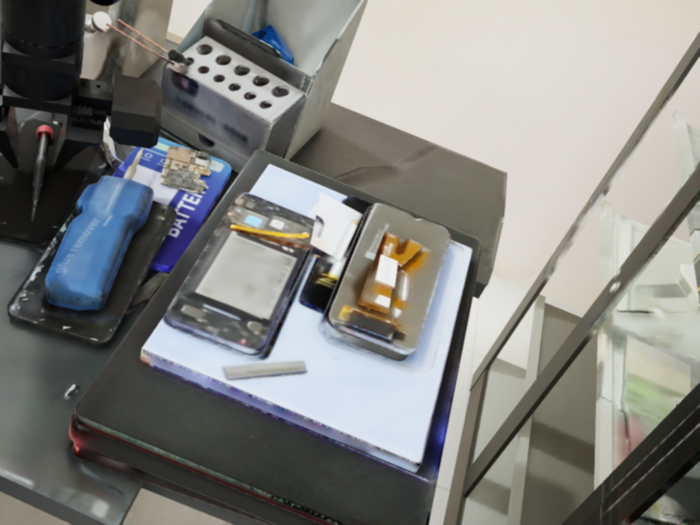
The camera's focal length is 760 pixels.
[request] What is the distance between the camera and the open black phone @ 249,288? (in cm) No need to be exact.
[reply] approx. 56 cm
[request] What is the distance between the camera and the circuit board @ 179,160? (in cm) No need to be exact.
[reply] approx. 74 cm
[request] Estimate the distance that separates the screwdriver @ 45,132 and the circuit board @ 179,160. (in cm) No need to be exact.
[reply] approx. 12 cm
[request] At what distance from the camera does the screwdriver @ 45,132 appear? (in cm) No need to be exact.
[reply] approx. 70 cm
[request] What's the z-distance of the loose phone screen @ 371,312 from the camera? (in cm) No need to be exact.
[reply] approx. 57 cm
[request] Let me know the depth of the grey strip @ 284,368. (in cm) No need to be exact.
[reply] approx. 53 cm
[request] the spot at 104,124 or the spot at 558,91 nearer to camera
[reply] the spot at 104,124
